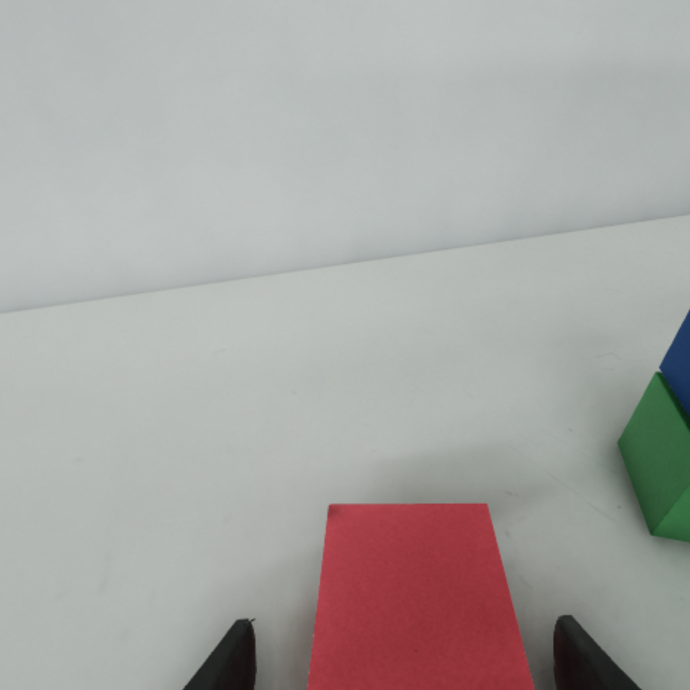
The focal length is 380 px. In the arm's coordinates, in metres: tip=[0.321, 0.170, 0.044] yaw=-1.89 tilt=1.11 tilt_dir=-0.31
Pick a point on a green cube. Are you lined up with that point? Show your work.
Green cube: at (662, 438)
Where the gripper would land if lowered straight down: (401, 673)
Error right in the image ≈ 0.112 m
Error up in the image ≈ 0.068 m
Image right, in the arm's axes = (cos(yaw), sin(yaw)) = (cos(-1.89), sin(-1.89)) = (-0.314, -0.949)
Image up, in the arm's axes = (-sin(yaw), cos(yaw)) = (0.949, -0.314)
Move = error right × image right + error up × image up = 0.112 × (-0.314, -0.949) + 0.068 × (0.949, -0.314) = (0.029, -0.128) m
Goal = tip + move = (0.321, 0.170) + (0.029, -0.128) = (0.350, 0.042) m
Distance to move = √(0.029² + (-0.128)²) = 0.131 m
Lined up (within 0.02 m)? 0.131 ≥ 0.02, so no
